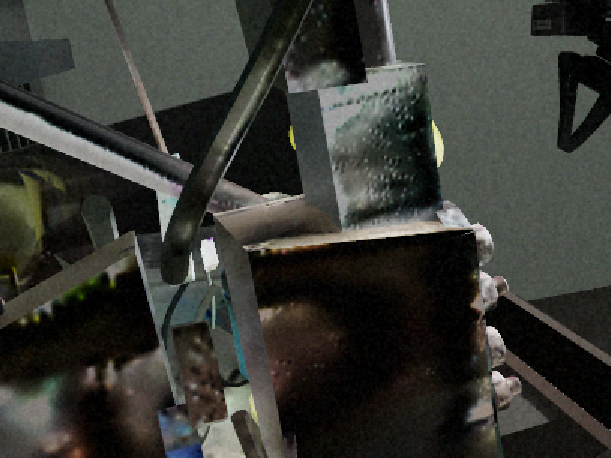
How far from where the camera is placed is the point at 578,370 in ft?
0.836

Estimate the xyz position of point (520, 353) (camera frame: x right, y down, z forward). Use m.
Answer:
(0.092, 0.053, 0.285)

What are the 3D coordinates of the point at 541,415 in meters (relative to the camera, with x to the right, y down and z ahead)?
(0.091, 0.072, 0.258)

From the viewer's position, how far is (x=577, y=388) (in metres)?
0.251

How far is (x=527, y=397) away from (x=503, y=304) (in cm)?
5.2

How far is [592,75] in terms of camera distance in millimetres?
563

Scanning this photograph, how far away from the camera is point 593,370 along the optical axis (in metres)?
0.249

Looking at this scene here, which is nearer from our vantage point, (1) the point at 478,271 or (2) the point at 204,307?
(1) the point at 478,271

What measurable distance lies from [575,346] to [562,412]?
0.026 metres

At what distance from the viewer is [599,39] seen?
21.34 inches

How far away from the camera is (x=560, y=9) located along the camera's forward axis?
1.565 feet

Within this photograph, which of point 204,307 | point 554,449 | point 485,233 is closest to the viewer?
point 485,233

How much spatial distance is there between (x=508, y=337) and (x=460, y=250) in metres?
0.098

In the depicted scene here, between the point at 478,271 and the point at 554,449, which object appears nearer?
the point at 478,271

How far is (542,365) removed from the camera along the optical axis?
0.271 m

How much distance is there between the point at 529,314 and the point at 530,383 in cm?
3.1

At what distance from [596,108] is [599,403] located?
404 millimetres

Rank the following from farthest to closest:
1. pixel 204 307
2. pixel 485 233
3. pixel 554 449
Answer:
1. pixel 204 307
2. pixel 554 449
3. pixel 485 233

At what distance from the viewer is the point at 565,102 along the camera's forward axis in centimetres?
56.4

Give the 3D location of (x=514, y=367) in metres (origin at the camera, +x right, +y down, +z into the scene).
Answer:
(0.088, 0.058, 0.283)

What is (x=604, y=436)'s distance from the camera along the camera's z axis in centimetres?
23.0

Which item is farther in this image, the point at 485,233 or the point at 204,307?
the point at 204,307
